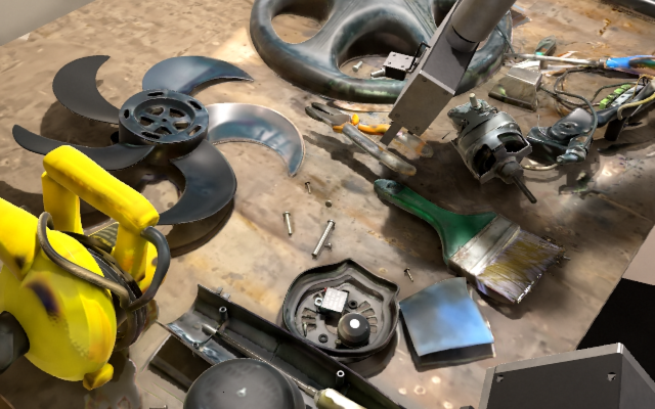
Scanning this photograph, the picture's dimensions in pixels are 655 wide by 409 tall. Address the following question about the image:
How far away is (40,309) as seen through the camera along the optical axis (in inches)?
23.01

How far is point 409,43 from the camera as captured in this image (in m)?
1.028

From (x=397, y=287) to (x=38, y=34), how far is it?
731 millimetres

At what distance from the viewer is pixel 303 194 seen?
0.856 meters

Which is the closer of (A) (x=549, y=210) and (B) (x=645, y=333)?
(A) (x=549, y=210)

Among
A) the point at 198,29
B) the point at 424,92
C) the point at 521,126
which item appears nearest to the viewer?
the point at 424,92

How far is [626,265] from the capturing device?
2.590ft

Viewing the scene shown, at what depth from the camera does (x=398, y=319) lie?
73.2cm

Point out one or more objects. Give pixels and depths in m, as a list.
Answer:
- pliers (375, 150): 0.852 m
- black cover plate (299, 285): 0.741 m
- green paintbrush (477, 245): 0.782 m
- grey fan motor (492, 134): 0.822 m
- grey paintbrush (523, 95): 0.985 m

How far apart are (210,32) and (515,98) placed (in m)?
0.485

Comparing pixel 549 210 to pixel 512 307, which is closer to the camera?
pixel 512 307

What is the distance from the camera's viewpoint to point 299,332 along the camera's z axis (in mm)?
705

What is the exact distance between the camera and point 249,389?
51.8cm

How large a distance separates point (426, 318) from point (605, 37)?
2.165 feet

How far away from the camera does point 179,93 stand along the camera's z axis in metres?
0.922

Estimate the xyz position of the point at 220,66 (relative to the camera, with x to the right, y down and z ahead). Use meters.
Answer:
(-0.157, -0.202, 1.015)

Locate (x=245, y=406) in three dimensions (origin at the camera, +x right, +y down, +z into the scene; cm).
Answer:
(-6.0, 14.8, 50.5)

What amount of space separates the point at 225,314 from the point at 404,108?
28.6 centimetres
